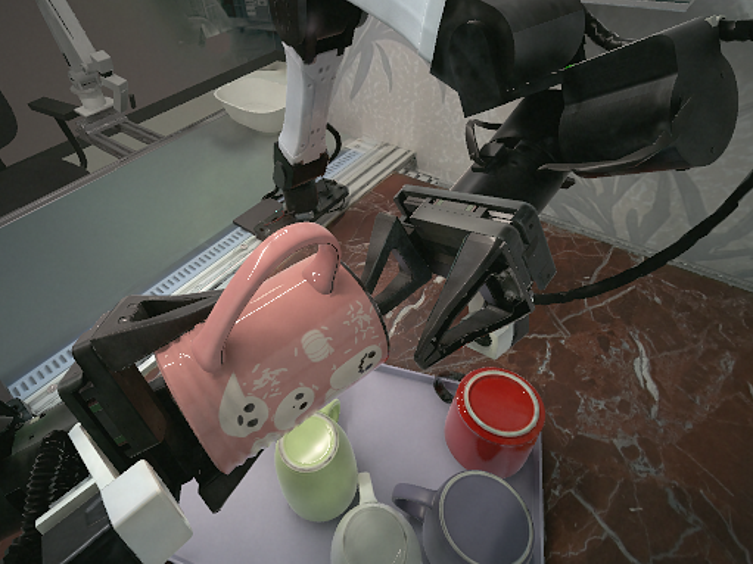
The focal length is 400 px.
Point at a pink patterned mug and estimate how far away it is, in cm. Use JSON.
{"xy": [242, 373], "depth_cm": 20.7}
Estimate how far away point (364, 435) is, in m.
0.474
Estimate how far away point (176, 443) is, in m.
0.260
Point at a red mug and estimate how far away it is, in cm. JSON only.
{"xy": [492, 426], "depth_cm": 38.5}
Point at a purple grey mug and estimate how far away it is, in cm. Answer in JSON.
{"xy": [476, 524], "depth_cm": 33.0}
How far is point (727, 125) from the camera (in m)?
0.213
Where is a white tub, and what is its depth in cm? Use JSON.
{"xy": [255, 99], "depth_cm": 116.3}
